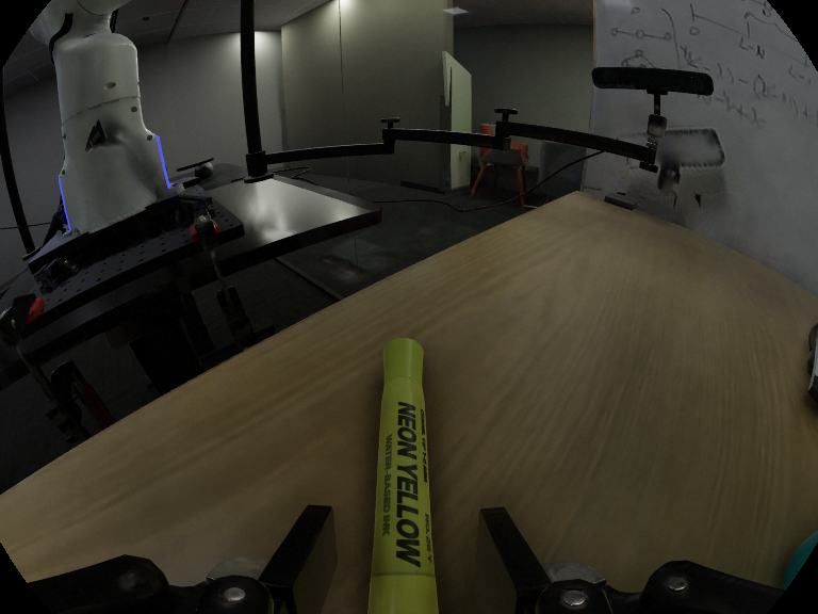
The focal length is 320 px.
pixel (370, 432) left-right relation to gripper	Left.
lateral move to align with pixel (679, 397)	Right: 14.3cm.
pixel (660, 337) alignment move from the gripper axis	Right: 16.4cm / up: 5.4cm.
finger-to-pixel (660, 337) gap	19.2cm.
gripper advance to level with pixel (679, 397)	4.7cm.
